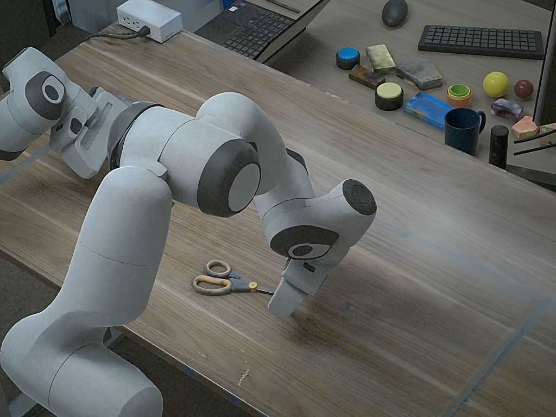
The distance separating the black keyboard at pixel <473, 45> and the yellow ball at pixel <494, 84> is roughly 0.6 ft.
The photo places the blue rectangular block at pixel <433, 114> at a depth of 9.2 ft.
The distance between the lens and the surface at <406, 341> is 7.0 ft.
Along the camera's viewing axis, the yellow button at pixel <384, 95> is 9.3 ft out.
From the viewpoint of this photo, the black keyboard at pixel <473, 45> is 9.8 ft away.
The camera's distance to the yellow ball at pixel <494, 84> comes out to 9.3 ft.
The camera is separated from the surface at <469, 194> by 7.9 ft.
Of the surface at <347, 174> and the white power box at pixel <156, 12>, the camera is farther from the white power box at pixel <156, 12>.
